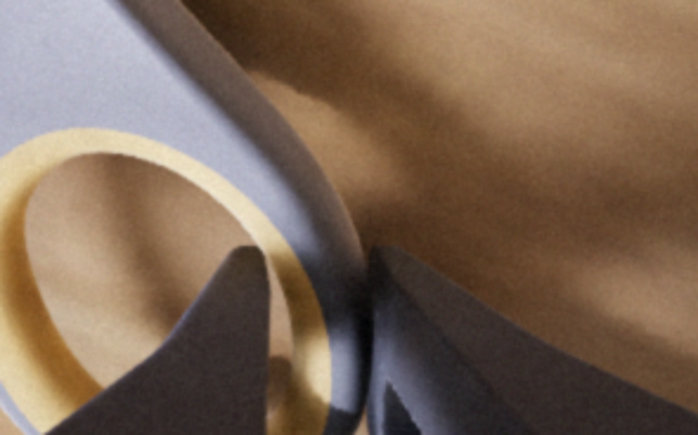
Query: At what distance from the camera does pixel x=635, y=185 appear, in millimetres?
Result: Estimated at 110 millimetres.
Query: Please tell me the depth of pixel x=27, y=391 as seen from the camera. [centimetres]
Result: That's 10.6 centimetres.
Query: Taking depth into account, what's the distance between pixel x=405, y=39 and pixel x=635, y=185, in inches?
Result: Straight line: 1.1 inches.
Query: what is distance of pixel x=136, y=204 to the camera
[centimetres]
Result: About 11.9 centimetres from the camera.
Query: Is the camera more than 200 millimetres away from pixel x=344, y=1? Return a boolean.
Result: false
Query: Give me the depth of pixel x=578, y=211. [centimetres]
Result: 11.2 centimetres from the camera.
